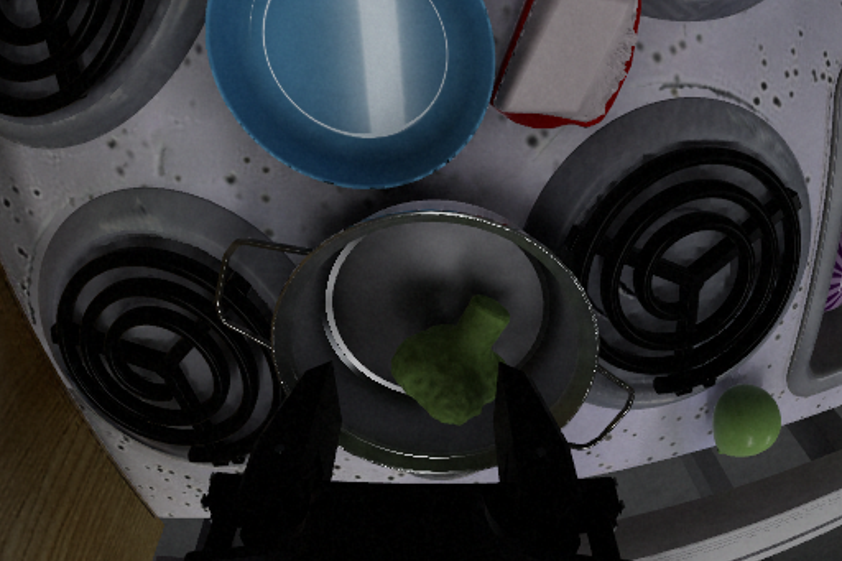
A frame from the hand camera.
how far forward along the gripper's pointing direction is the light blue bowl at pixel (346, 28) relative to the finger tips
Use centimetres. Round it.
roughly 3 centimetres
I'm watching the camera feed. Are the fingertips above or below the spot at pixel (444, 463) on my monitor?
above
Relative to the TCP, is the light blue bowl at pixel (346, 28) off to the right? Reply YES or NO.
NO
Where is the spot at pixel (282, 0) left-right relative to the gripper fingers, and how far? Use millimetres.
left by 38 millimetres
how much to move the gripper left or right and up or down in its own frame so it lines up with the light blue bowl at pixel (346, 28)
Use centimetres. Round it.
left by 2 centimetres and up by 10 centimetres
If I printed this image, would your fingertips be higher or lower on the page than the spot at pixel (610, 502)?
higher
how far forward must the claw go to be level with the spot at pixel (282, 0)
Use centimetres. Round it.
roughly 3 centimetres
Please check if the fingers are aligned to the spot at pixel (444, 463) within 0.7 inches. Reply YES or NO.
NO
